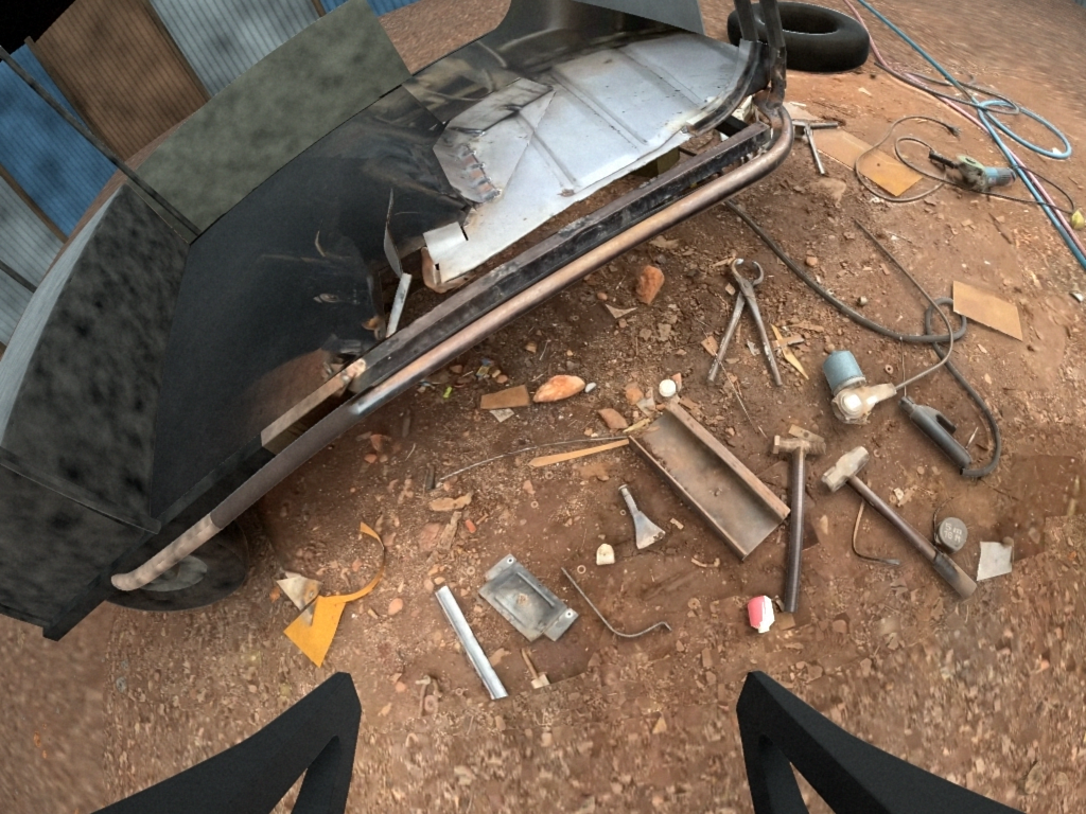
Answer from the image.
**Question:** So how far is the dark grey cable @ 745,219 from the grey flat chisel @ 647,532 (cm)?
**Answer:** Looks like 87.4 centimetres.

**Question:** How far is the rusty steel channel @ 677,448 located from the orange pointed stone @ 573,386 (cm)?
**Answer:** Approximately 25.9 centimetres.

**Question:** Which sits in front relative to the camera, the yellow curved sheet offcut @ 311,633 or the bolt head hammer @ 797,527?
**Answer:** That's the bolt head hammer.

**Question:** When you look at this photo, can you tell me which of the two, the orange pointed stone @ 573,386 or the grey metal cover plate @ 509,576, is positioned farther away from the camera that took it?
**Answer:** The orange pointed stone, it's more distant.

